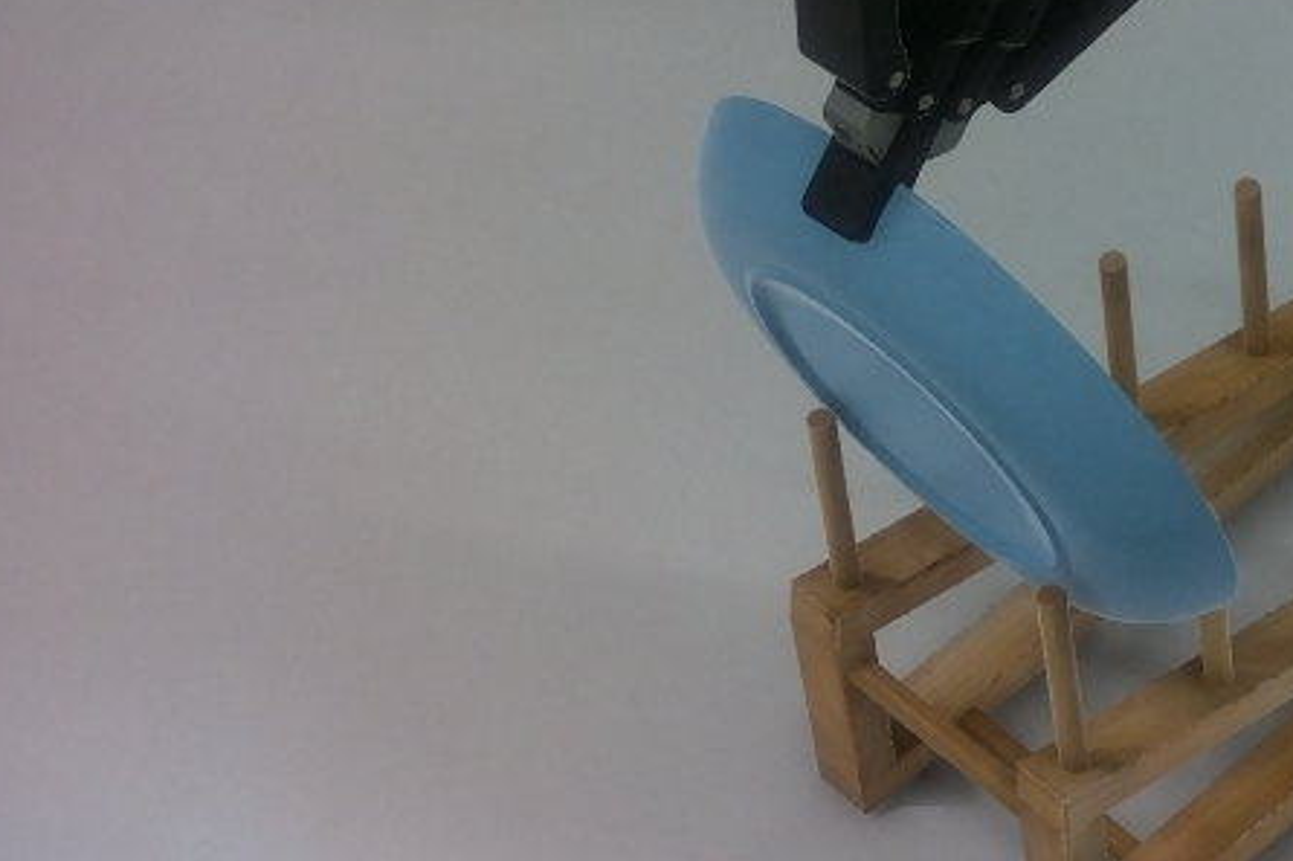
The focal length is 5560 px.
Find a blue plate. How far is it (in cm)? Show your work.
Location: (926, 331)
Edges: (704, 127), (1194, 617)
Apparent size = sqrt((1194 - 704)**2 + (617 - 127)**2) = 693 px
Physical size ~ 18.8 cm
Distance = focal length * physical size / apparent size = 5560 * 18.8 / 693 = 150.8 cm
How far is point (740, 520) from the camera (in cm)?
177.9
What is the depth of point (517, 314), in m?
1.84
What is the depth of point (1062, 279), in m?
1.83
